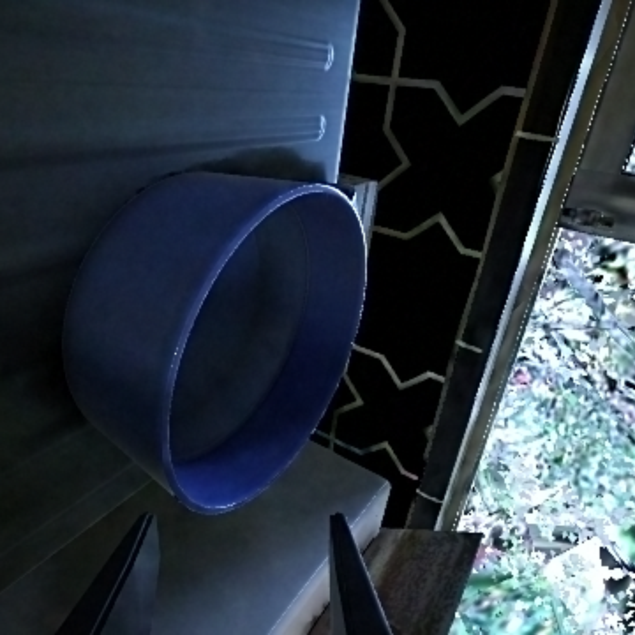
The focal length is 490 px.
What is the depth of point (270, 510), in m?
0.32
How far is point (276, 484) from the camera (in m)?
0.35
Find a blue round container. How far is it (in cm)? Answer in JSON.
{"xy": [251, 268], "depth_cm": 17.0}
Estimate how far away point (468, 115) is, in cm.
33.8
